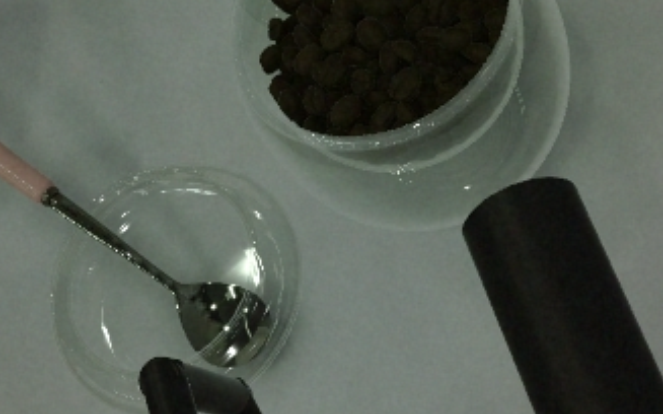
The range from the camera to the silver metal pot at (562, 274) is 146 millimeters.
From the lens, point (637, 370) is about 142 millimeters away.
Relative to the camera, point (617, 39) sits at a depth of 486 millimeters.
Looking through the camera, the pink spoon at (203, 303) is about 486 millimeters away.
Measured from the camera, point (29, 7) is 577 millimeters away.
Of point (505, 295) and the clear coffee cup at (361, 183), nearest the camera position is point (505, 295).
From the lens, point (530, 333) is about 146 millimeters away.
